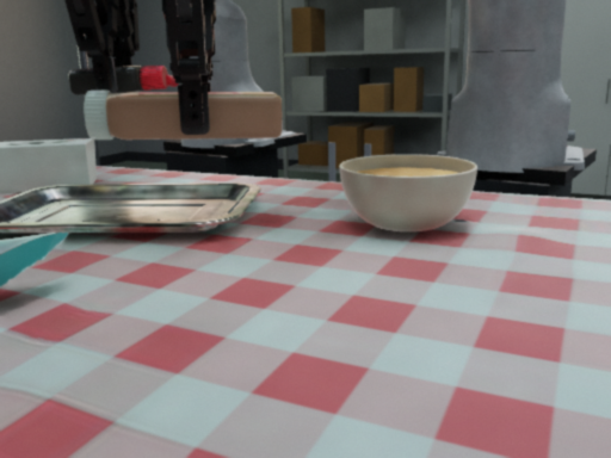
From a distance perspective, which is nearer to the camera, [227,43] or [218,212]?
[218,212]

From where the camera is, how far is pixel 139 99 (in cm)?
44.5

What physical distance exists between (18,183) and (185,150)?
1.153 ft

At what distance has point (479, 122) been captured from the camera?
709mm

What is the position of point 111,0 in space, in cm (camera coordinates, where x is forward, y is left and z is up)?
(60.8, 20.4, 24.0)

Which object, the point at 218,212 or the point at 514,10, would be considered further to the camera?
the point at 514,10

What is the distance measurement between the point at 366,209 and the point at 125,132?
0.200m

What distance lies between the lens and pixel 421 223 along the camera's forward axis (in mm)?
469

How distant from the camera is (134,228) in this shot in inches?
19.50

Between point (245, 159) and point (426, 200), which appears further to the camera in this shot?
point (245, 159)

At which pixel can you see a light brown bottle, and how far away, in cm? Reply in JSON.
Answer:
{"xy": [240, 113], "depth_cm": 45.7}

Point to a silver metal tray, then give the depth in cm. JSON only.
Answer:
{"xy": [35, 204], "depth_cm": 60.8}

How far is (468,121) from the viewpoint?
0.725m

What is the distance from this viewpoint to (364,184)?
46.3 cm

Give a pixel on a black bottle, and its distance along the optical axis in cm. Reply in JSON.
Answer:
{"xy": [128, 78], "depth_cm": 62.9}

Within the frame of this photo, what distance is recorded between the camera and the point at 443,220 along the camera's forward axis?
1.550ft

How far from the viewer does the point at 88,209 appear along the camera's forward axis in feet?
1.951

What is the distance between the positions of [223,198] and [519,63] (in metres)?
0.375

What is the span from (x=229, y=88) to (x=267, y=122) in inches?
20.78

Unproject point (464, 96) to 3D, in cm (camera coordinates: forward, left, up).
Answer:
(73.5, -20.2, 16.9)
